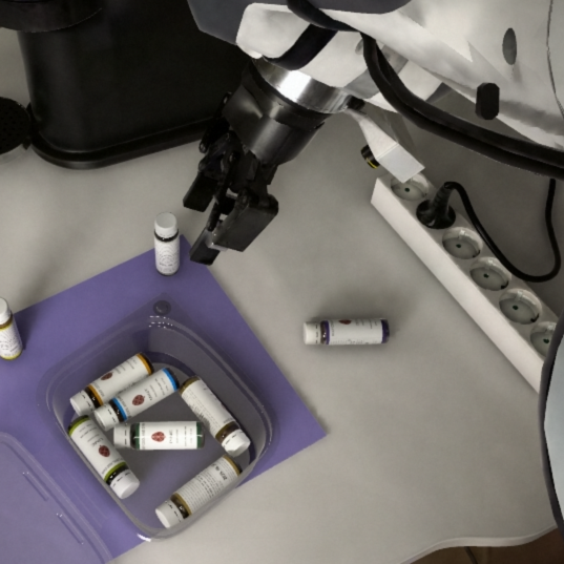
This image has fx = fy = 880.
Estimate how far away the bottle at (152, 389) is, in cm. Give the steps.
True span: about 6.4 cm
Edge pixels: (114, 412), (176, 376)
Span in the image = sqrt((176 - 114)^2 + (412 - 376)^2) = 72 px
Depth = focal length * true span / span in the image = 880 * 6.4 / 72 = 78.2 cm
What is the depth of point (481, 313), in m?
0.834
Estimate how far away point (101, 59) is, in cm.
86.0
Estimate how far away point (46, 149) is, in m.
0.965
